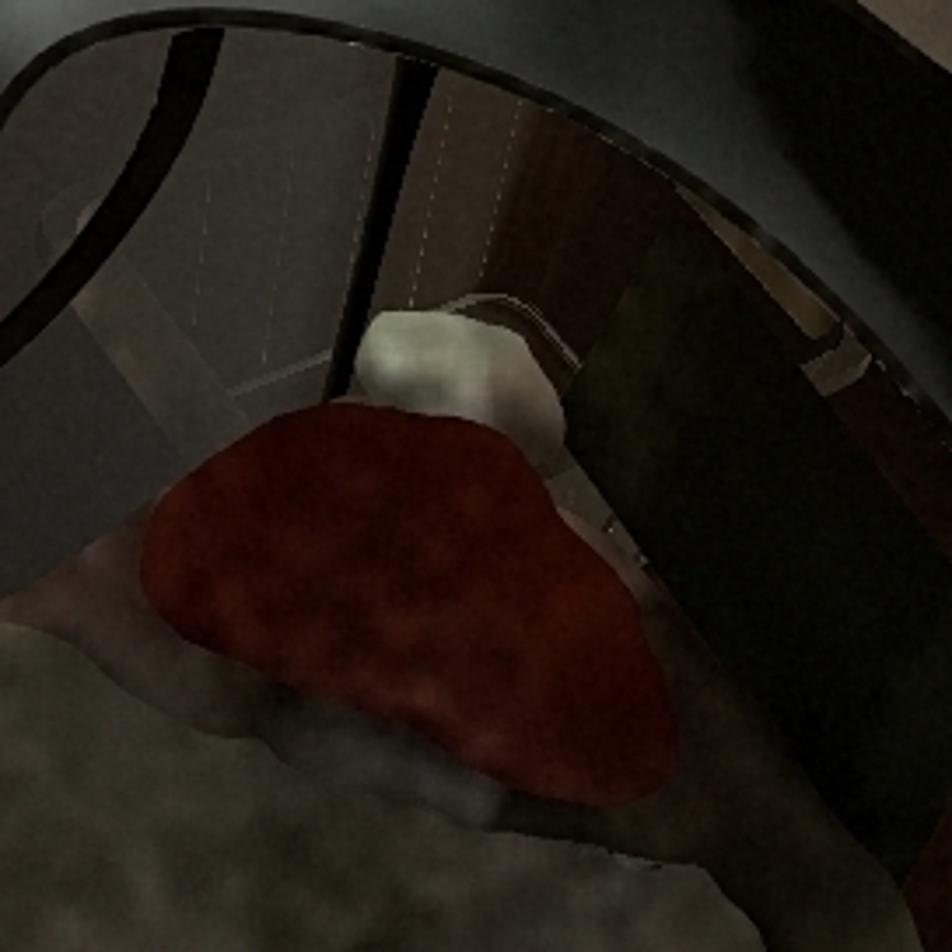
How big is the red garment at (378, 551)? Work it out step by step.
Actual size ≈ 12.6 cm
Edge pixels: (194, 469), (664, 680)
Size in pixels = sqrt((664 - 194)^2 + (680 - 469)^2) = 515 px
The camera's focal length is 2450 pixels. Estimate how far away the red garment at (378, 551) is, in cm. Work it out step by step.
Depth = focal length * actual size / size in pixels = 2450 * 12.6 / 515 = 59.9 cm
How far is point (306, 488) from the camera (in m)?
0.59
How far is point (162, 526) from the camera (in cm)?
59.9
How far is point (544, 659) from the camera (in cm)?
57.1
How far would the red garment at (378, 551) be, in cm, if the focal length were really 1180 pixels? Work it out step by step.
Depth = focal length * actual size / size in pixels = 1180 * 12.6 / 515 = 28.9 cm
